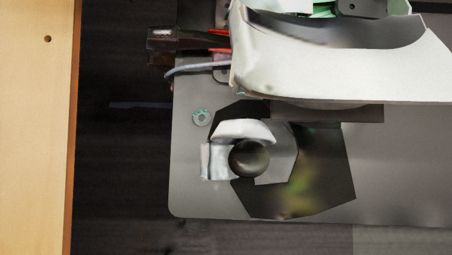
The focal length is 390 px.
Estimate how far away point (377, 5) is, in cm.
40.6
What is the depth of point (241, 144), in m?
0.349
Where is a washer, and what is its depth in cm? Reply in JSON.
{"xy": [206, 114], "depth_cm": 43.8}
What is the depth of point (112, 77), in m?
1.276
